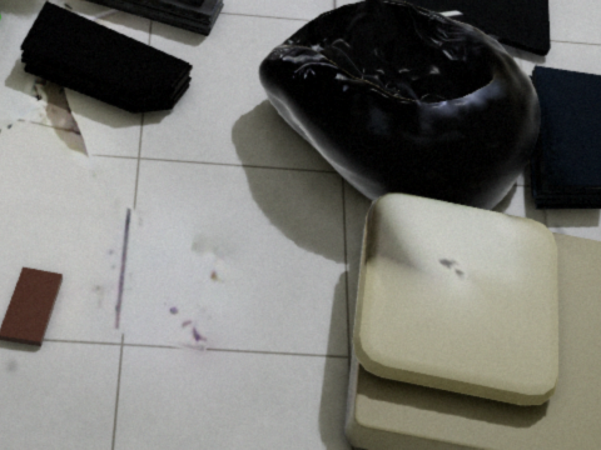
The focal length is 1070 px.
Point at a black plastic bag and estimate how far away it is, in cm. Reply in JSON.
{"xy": [447, 118], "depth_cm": 143.3}
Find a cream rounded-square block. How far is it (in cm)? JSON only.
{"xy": [430, 273], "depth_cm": 137.2}
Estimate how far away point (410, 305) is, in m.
1.343
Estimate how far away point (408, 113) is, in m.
1.424
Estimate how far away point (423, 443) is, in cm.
130.7
